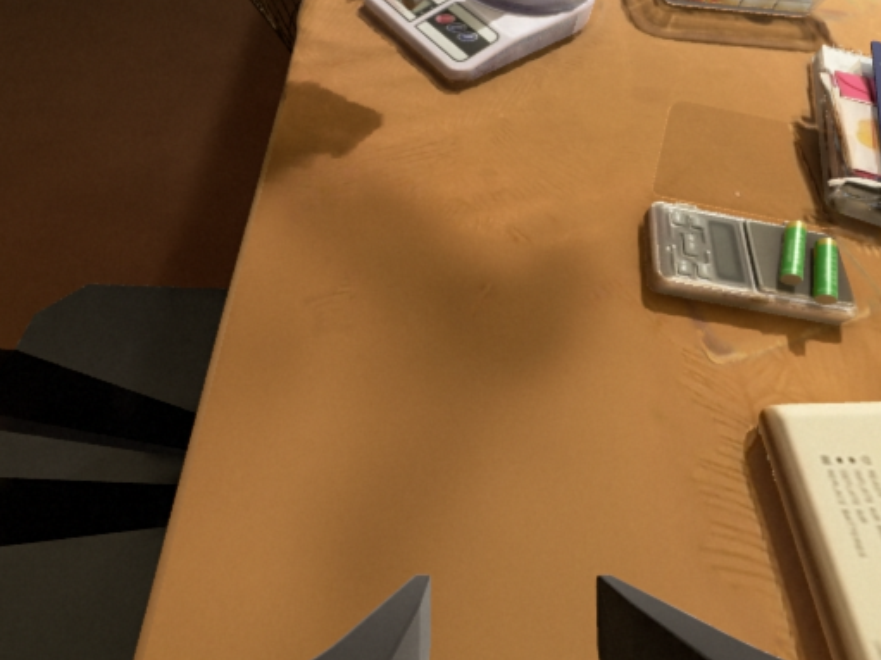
Operator: how to center the jaws on pixel (647, 159)? left or right, up or down, how much
(in centimetres) Round it. Use signs: + is left and up.
Robot: (-13, 16)
Operator: how to center the jaws on pixel (681, 49)? left or right, up or down, how much
(in centimetres) Round it. Count left and up as positive.
Robot: (-19, 29)
Operator: How far off are the gripper fingertips from pixel (481, 81), in centimetres? Round it.
Robot: 34
